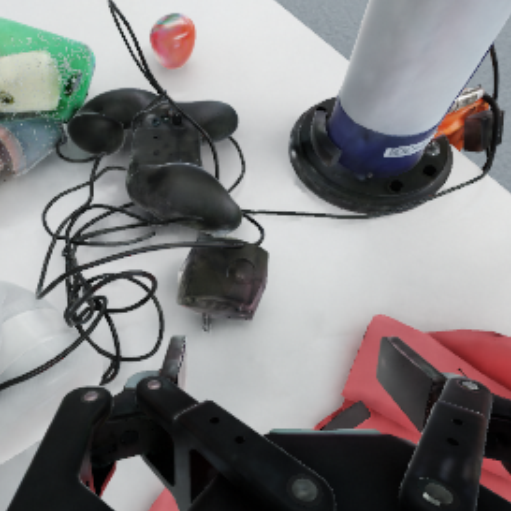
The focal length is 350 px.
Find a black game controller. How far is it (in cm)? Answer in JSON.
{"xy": [180, 186], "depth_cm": 29.2}
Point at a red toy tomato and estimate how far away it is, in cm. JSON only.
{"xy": [169, 47], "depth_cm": 41.5}
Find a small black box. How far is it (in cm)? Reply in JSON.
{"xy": [233, 296], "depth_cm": 24.7}
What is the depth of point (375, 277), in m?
0.304
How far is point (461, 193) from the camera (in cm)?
34.1
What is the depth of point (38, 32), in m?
0.371
